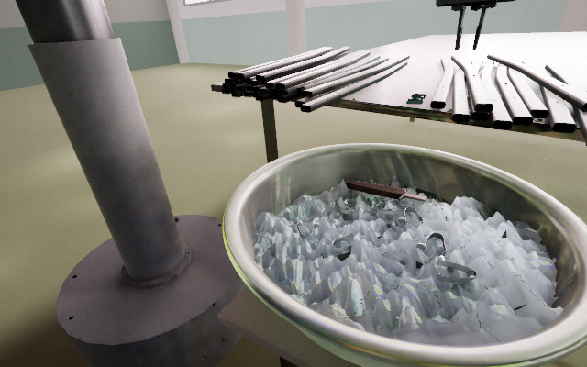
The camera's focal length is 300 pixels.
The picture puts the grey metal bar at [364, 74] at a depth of eighty-six centimetres.
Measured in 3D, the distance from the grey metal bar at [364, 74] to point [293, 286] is seventy-three centimetres.
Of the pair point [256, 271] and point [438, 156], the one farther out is point [438, 156].
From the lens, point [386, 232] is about thirty-eight centimetres away.
